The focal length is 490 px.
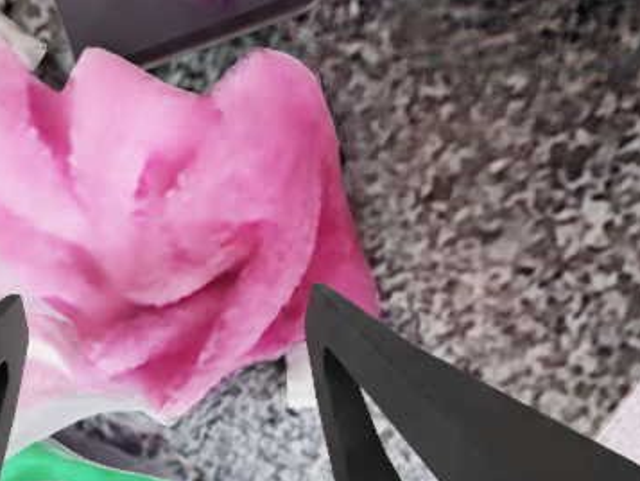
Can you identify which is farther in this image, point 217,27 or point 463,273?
point 463,273

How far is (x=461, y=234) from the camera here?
250 mm

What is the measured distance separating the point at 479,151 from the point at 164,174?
0.143 meters

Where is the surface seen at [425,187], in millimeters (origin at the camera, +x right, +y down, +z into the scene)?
(43, -26, 243)

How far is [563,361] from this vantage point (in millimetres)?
268

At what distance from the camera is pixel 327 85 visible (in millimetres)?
228

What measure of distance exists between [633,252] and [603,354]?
4.9 centimetres

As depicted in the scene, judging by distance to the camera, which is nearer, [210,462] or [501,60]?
[501,60]

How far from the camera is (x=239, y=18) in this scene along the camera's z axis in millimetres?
189

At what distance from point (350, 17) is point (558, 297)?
15.8 centimetres

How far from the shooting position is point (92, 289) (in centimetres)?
20.3

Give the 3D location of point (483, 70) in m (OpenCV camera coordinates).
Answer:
(0.066, -0.075, 0.235)

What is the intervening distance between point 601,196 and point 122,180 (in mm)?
208

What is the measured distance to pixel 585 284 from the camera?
261mm

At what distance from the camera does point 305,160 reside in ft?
0.652

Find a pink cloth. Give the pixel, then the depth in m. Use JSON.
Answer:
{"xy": [210, 241], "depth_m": 0.196}

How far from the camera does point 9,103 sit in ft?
0.497
